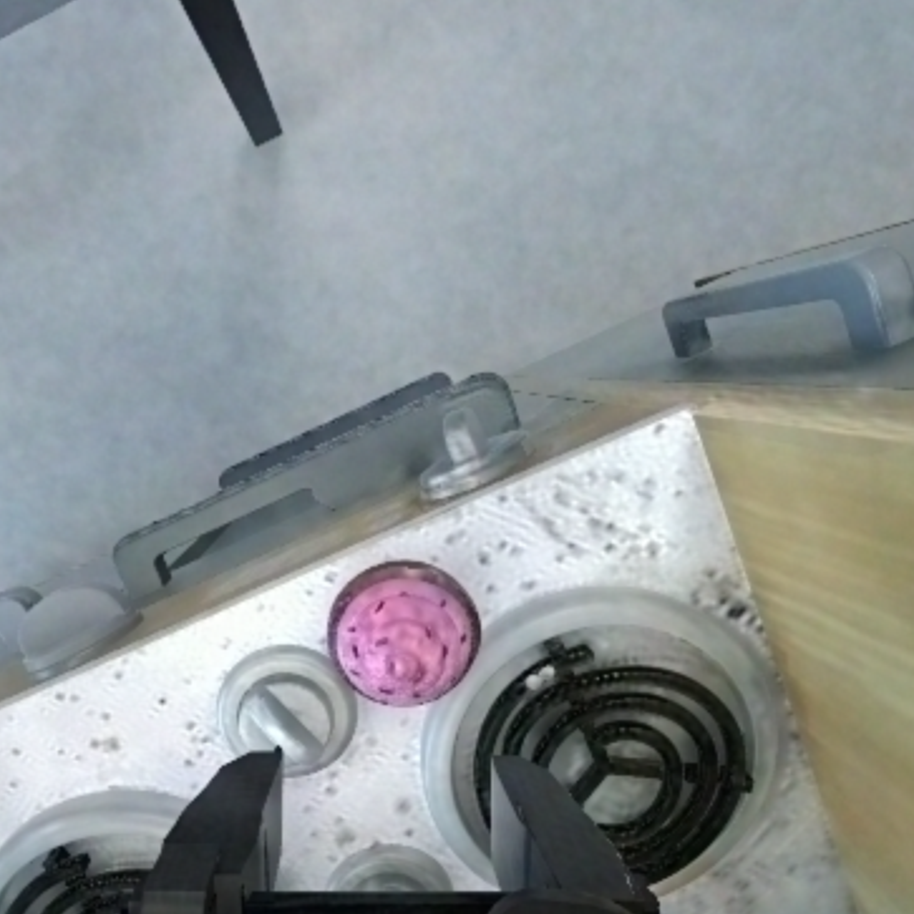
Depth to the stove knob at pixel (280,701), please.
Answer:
25.6 cm
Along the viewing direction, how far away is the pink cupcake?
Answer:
21.2 cm
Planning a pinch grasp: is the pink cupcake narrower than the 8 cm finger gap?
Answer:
yes
